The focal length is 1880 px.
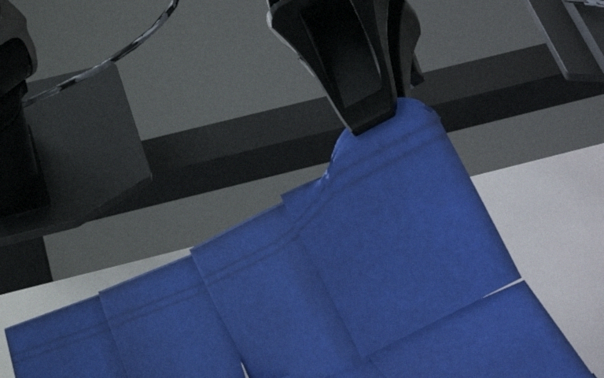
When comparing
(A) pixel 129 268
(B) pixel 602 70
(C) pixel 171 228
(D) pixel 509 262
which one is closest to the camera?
(D) pixel 509 262

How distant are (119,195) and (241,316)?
2.046 ft

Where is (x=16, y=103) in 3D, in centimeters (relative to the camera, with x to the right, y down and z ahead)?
(-21.2, -6.4, 139.9)

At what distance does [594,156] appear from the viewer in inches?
57.69

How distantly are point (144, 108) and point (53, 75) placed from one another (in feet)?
0.478

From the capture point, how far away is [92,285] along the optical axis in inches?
55.19

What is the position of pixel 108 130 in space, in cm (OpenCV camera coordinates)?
(-15.7, -4.7, 152.1)

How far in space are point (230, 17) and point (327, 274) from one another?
1.874m

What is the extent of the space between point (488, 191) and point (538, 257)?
7.4 cm

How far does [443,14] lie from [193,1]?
1.172 ft

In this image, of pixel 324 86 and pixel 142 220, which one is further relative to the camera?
pixel 142 220

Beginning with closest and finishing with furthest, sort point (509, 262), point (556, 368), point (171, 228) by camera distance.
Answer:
point (509, 262) < point (556, 368) < point (171, 228)

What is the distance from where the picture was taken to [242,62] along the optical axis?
2.601 meters

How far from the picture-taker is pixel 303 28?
2.697 ft

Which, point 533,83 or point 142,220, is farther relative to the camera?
point 142,220

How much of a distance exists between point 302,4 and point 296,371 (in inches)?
6.51

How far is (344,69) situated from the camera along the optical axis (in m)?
0.816

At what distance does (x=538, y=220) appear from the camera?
1.425m

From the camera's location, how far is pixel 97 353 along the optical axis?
94.1cm

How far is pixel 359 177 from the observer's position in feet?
2.631

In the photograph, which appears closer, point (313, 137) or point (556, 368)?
point (556, 368)

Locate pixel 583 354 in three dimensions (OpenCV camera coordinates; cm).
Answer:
(20.1, 11.8, 134.3)

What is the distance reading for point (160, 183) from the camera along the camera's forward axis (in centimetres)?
156.2
